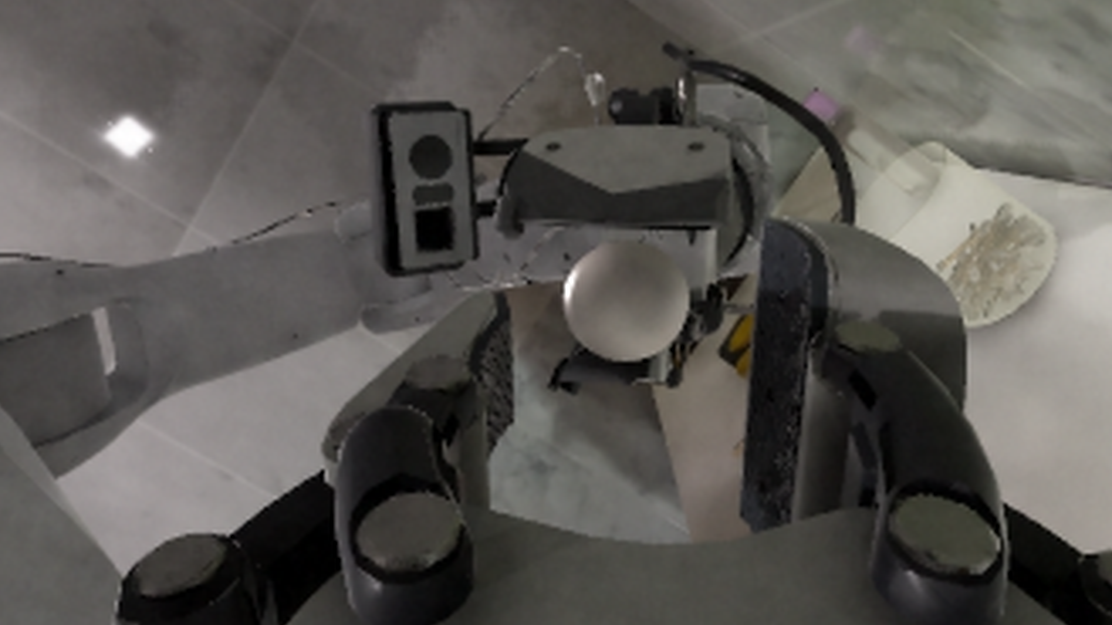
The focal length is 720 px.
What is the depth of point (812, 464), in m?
0.09
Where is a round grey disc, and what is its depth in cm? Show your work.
Pixel: (610, 285)
Edges: (564, 300), (689, 300)
Apparent size = 689 - 564 = 125 px
Physical size ≈ 3.0 cm
Depth = focal length × physical size / apparent size = 720 × 3.0 / 125 = 17.3 cm
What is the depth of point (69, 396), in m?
0.42
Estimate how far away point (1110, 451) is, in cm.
28.6
